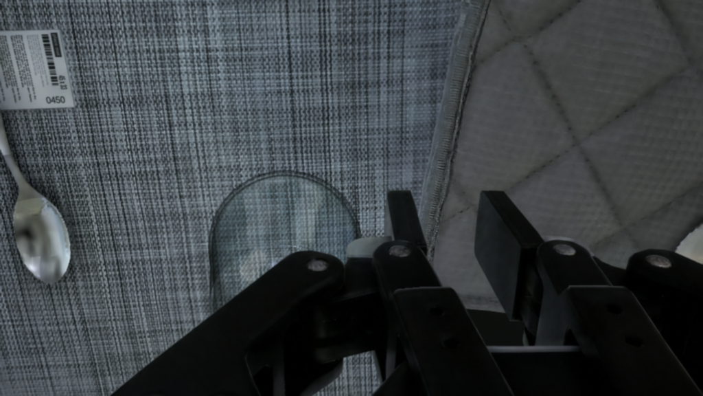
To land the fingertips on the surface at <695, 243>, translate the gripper 5.4 in right, 2.0 in down and 3.2 in forward.
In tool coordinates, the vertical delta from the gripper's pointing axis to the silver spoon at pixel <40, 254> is 4.0 in down.
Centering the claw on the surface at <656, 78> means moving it 4.0 in right and 1.1 in up.
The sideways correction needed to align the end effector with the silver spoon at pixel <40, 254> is 8.8 in left.
